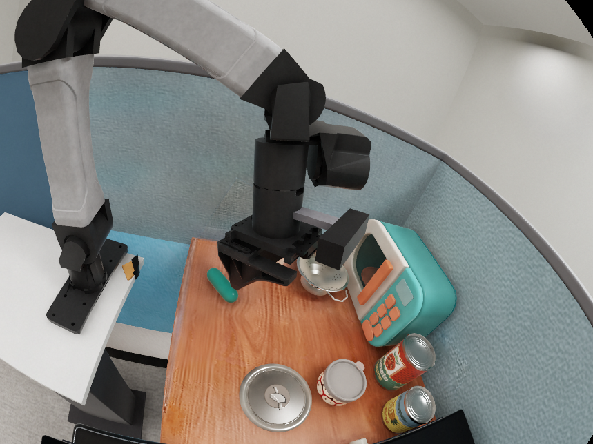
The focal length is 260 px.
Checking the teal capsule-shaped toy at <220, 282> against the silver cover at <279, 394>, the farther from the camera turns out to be the teal capsule-shaped toy.
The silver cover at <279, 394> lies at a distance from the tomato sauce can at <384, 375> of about 171 millimeters.
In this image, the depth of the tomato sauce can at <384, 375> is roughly 338 millimeters.
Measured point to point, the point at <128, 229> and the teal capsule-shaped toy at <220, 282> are 244 millimeters apart.
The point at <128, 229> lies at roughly 444 millimeters from the camera.
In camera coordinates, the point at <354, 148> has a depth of 258 millimeters.
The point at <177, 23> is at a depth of 150 millimeters.
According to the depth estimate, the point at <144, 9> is 133 millimeters from the camera.
